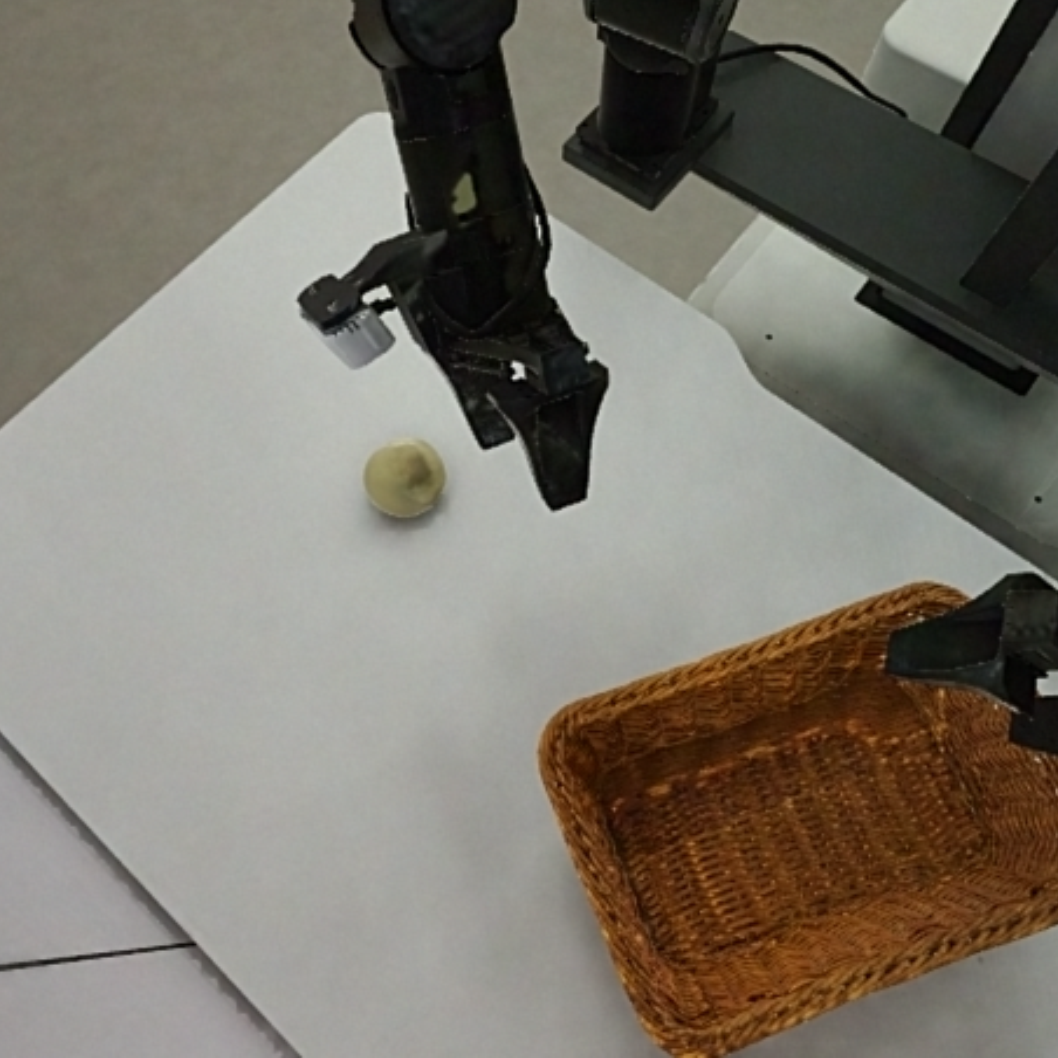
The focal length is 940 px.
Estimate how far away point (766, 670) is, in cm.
58.4
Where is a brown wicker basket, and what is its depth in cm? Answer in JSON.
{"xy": [820, 775], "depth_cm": 60.4}
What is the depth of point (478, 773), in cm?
63.5
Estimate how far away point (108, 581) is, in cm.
70.0
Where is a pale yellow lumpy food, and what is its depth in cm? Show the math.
Position in the image: (420, 476)
Opposite edges: (376, 505), (432, 449)
Size in pixels = sqrt((432 - 376)^2 + (505 - 449)^2) = 79 px
Actual size: about 5.8 cm
Distance = focal length * actual size / size in pixels = 940 * 5.8 / 79 = 69.0 cm
